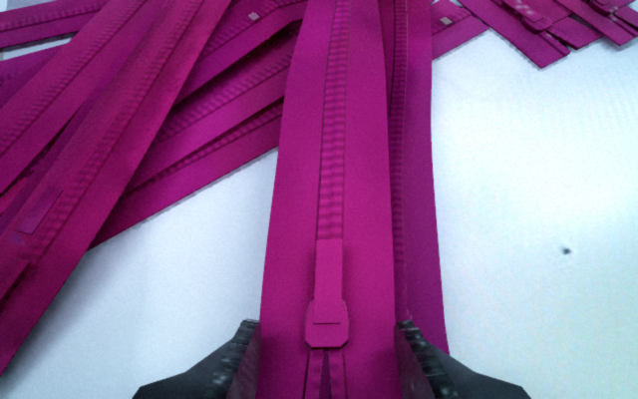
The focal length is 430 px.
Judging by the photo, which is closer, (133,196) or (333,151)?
(333,151)

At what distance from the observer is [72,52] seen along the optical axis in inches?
7.38

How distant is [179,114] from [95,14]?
8.7 centimetres

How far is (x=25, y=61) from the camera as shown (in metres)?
0.20

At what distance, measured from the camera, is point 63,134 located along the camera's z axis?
16.0 centimetres

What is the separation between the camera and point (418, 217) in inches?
5.90

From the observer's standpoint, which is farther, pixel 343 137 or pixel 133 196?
pixel 133 196

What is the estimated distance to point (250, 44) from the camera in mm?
187

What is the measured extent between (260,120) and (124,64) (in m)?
0.06

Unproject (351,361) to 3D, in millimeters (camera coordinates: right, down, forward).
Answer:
(7, 36, 96)

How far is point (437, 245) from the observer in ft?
0.47

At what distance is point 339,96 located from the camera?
137 millimetres

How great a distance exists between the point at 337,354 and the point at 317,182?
47 millimetres

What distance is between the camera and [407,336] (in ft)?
0.26

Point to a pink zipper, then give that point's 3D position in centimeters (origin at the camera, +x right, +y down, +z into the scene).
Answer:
[107, 159], at (-7.4, -1.4, 15.1)

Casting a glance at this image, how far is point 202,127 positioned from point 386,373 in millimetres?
118

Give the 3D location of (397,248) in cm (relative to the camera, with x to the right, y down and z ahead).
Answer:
(2.6, 1.6, 14.3)

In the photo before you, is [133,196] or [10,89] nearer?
[133,196]
